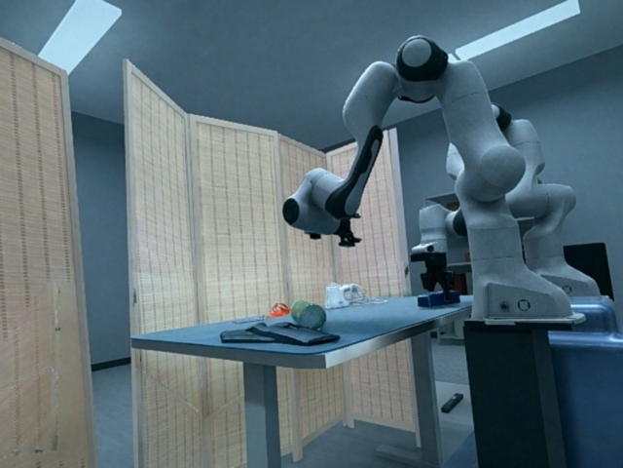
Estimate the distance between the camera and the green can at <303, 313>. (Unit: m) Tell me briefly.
Maybe 0.93 m.
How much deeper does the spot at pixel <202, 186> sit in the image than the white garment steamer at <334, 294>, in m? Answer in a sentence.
That's about 0.25 m.
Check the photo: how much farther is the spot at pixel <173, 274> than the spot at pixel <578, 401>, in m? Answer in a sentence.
The spot at pixel <173, 274> is 0.62 m farther back.
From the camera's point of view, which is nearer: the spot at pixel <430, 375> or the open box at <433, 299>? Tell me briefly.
Going with the open box at <433, 299>.
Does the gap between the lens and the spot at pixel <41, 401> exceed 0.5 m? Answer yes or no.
yes
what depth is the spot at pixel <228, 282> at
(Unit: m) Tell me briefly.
About 1.78 m from the camera.
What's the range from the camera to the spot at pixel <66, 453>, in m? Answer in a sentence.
Its depth is about 1.17 m.
